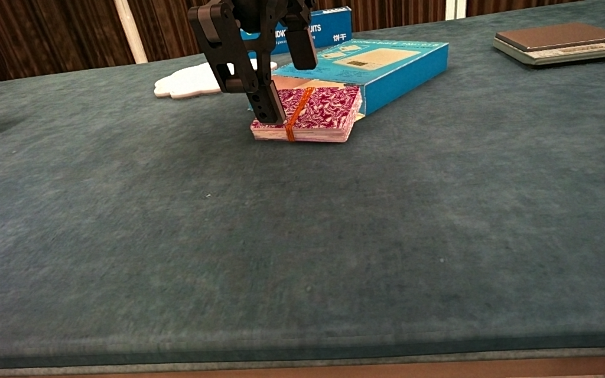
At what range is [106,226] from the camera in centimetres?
26.8

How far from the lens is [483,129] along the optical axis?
1.035 feet

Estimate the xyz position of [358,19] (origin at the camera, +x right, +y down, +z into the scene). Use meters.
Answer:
(0.148, -0.449, 1.045)

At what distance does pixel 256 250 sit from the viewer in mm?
222

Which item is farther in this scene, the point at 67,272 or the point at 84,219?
the point at 84,219

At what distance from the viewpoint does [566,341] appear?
15.8 centimetres

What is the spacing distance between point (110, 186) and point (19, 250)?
0.083m

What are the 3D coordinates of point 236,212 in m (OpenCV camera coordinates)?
(-0.043, 0.015, 0.260)

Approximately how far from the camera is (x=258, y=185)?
28.7cm

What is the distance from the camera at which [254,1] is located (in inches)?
10.25

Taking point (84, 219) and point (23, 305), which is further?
point (84, 219)

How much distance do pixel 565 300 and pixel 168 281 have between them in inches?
7.32

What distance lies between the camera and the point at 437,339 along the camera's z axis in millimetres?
161

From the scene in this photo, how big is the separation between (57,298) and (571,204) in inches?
11.15

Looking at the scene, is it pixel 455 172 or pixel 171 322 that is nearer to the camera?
pixel 171 322

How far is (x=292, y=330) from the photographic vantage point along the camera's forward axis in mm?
170

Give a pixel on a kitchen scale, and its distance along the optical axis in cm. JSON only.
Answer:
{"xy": [551, 51], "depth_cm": 42.2}
